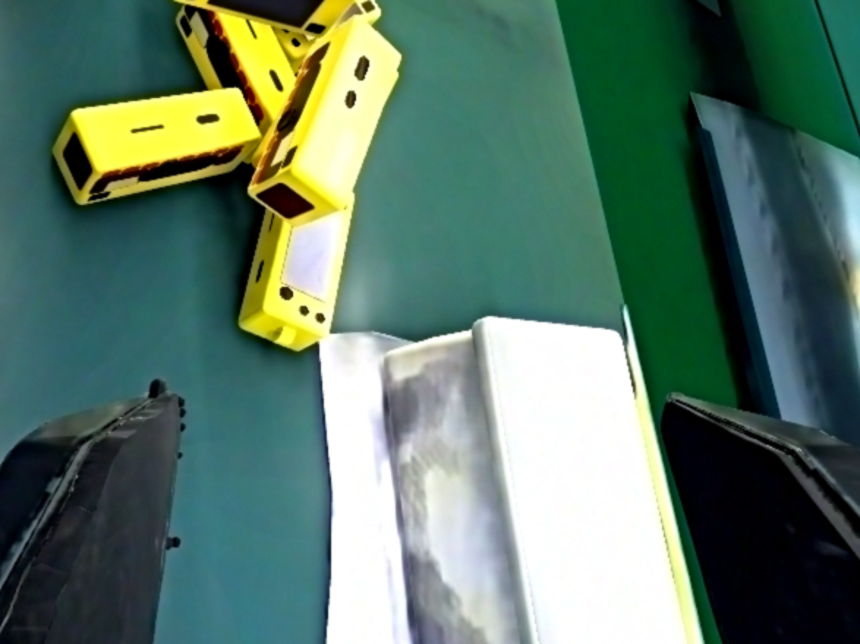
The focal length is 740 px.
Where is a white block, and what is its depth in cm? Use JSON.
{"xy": [548, 631], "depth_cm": 20.9}
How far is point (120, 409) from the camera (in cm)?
9.2
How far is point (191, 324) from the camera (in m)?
0.24
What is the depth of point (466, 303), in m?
0.32
